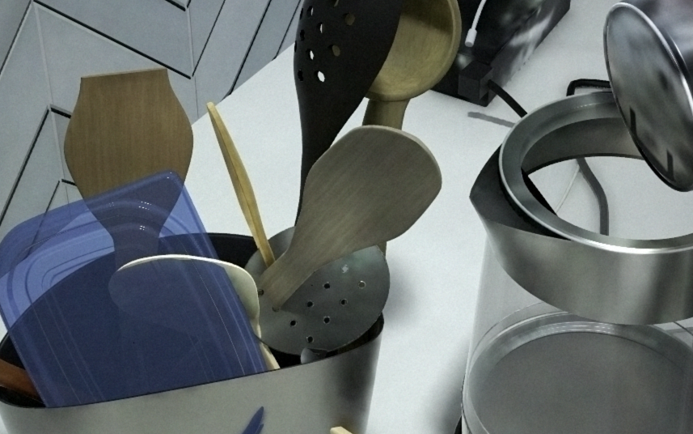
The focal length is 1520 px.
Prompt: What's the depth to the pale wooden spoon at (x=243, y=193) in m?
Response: I'd say 0.732 m.

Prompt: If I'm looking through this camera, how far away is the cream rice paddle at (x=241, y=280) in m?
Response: The depth is 0.767 m.

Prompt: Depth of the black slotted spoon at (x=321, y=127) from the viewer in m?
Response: It's roughly 0.755 m from the lens.

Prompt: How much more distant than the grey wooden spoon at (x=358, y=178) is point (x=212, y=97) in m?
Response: Around 0.489 m deeper.

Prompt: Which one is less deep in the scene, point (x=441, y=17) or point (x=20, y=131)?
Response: Looks like point (x=441, y=17).

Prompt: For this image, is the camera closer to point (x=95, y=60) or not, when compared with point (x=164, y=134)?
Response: No

